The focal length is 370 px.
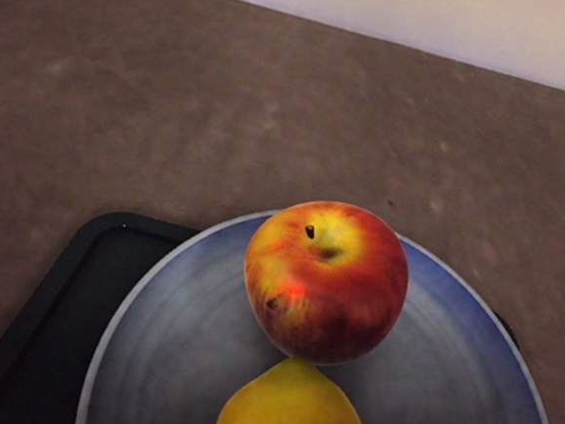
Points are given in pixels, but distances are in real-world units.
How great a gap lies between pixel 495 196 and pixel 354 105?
0.154 m

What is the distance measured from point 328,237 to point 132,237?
126 millimetres

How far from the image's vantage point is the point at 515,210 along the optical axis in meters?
0.305

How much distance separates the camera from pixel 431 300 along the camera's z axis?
206 mm

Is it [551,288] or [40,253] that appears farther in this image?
[551,288]

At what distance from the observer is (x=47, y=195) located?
23.6 centimetres

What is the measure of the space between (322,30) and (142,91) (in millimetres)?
247

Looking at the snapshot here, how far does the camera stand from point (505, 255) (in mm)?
269

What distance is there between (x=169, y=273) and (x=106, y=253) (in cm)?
5.3

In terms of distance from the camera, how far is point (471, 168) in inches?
13.09

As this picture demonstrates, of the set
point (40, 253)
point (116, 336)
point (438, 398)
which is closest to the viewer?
point (116, 336)

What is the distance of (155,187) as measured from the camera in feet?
0.835

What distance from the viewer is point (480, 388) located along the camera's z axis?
0.585 feet

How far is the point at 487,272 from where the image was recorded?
0.255m

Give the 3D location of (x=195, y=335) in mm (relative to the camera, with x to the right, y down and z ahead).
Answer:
(-43, 62, 179)

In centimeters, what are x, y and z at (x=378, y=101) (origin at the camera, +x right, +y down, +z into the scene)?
(9.8, -11.2, 37.8)

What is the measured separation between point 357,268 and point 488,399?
11.2 centimetres

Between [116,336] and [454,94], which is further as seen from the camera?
[454,94]

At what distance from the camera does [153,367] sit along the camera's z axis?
0.165 meters

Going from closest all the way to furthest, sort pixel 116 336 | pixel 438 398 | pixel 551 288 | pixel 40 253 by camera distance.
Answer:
pixel 116 336, pixel 438 398, pixel 40 253, pixel 551 288

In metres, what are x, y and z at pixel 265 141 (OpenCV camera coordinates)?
(-0.014, -0.058, 0.306)

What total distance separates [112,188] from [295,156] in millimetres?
137

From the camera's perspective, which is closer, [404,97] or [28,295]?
[28,295]
